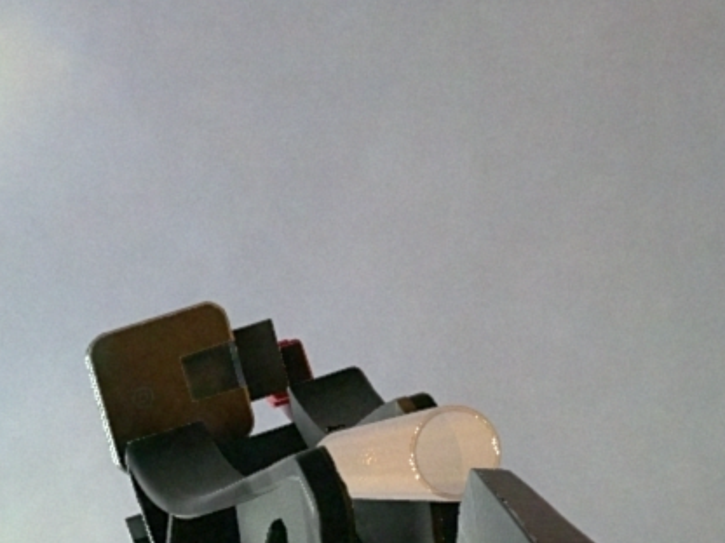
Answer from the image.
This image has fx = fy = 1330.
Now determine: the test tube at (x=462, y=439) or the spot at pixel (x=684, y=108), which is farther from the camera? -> The spot at pixel (x=684, y=108) lies farther out.
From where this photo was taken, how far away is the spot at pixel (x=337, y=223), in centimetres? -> 78.8 centimetres or so.
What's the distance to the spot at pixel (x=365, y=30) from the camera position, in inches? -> 31.7 inches or so.
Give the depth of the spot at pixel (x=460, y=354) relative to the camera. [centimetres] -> 76.1 centimetres from the camera.
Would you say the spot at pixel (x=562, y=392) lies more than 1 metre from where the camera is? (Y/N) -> N
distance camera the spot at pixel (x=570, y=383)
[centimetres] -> I'd say 74.6 centimetres.
